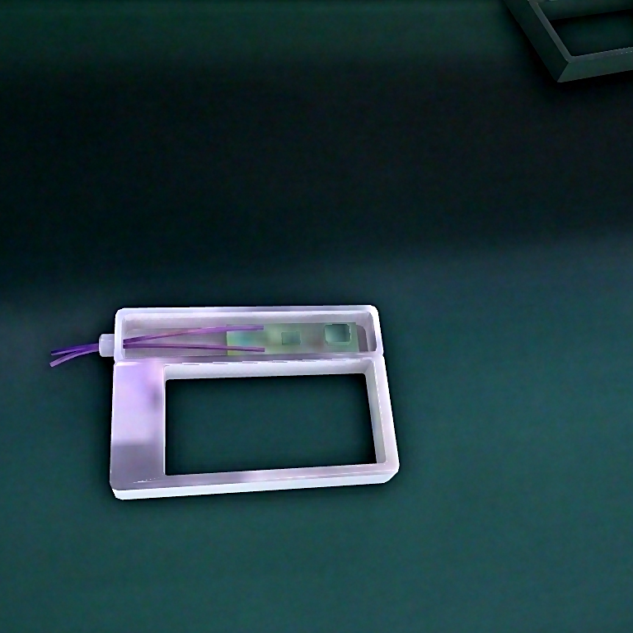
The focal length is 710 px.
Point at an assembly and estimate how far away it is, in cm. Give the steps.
Position in the image: (147, 350)
Endpoints: (112, 404), (388, 387)
Apparent size = sqrt((388 - 112)^2 + (404 - 387)^2) = 277 px
Real size: about 8.6 cm
Distance from the camera = focal length * real size / apparent size = 710 * 8.6 / 277 = 22.0 cm
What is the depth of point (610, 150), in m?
0.315
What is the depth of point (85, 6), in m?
0.299
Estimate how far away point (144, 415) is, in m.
0.212
